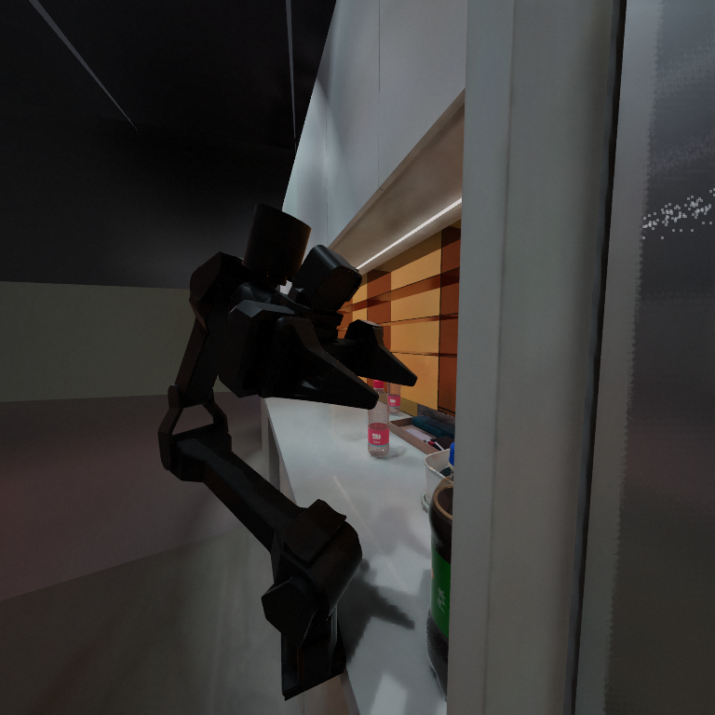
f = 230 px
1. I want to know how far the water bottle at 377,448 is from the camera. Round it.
67 centimeters
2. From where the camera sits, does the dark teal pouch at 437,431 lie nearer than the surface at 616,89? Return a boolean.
false
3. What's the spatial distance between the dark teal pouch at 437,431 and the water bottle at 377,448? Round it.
25 centimeters
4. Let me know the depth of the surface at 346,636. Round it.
27 centimeters
